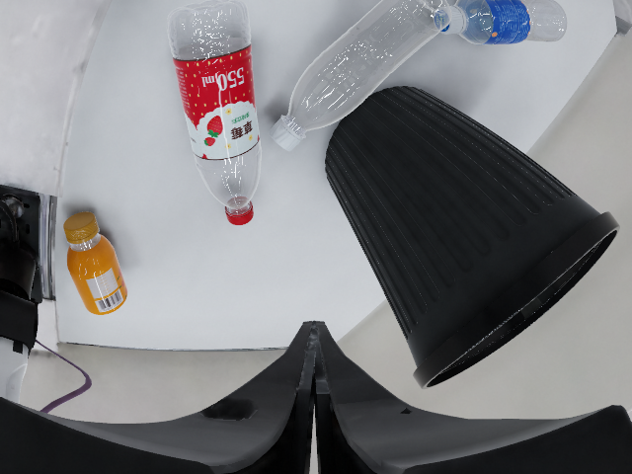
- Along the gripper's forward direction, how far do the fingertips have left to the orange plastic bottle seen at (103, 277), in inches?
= 4.8
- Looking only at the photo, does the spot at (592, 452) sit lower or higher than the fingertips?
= lower
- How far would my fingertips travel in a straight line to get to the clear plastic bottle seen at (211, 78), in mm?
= 181
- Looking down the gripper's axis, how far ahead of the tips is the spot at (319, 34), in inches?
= 10.0
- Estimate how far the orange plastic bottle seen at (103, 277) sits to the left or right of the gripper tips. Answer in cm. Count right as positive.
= -23.7
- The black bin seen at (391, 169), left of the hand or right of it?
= right
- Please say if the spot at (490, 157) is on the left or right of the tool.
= right
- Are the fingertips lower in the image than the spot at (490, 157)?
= yes
